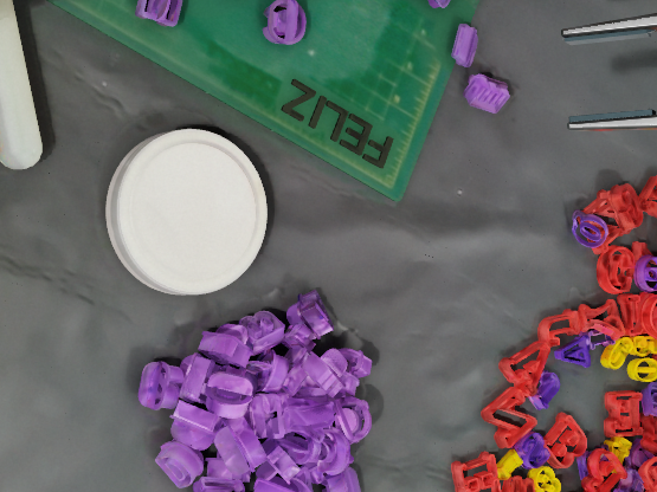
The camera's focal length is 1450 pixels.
Between the point at 346,454 and the white round lid at 160,209, what's the distance in inches?
7 inches
Is the white round lid at 160,209 nearer to the camera than the point at 654,148, or the other way round?
The white round lid at 160,209
If I'm looking through this camera, how far away is the point at 439,97 in inches?
39 inches
What's the depth to the point at 490,134 in inches?
40 inches
Does the point at 172,390 lie beyond 20 inches of the camera?
Yes
Which of the point at 555,224 and the point at 346,454 is the camera farther from?
The point at 555,224
Give the depth of the point at 603,338 relative to the camera. I need it in inches.
41 inches
